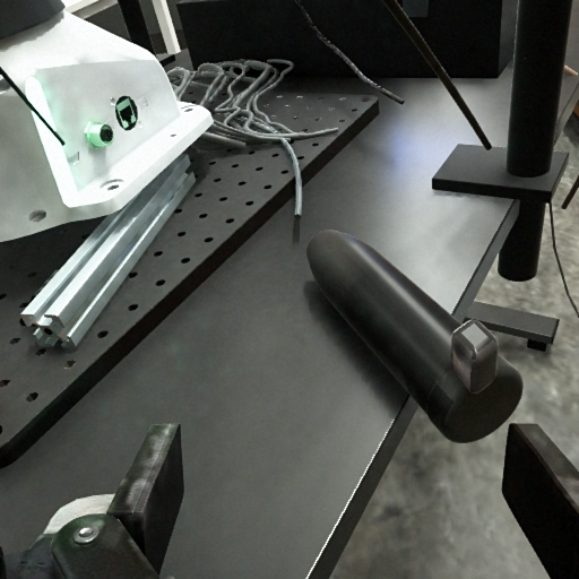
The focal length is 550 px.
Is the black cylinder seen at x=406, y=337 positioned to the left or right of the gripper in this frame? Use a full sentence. Horizontally, the black cylinder seen at x=406, y=337 is offset from the gripper to the right.
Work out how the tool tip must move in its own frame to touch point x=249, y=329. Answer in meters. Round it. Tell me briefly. Go 0.04 meters left, 0.03 meters down and 0.17 meters forward.
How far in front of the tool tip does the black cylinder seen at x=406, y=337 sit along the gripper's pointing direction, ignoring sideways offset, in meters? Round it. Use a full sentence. The approach depth from the fingertips to the black cylinder seen at x=406, y=337 is about 0.09 meters.
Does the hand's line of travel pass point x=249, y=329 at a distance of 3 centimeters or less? no
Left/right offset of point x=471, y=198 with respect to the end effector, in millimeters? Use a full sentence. Laterally, point x=471, y=198 lies away from the gripper tips by 116 millimeters right.
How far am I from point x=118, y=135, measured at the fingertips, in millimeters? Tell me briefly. Point x=118, y=135 sits 299 millimeters from the gripper's fingertips.
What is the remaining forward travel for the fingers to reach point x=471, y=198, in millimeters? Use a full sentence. Along the gripper's pointing direction, point x=471, y=198 lies ahead of the fingertips by 257 millimeters.
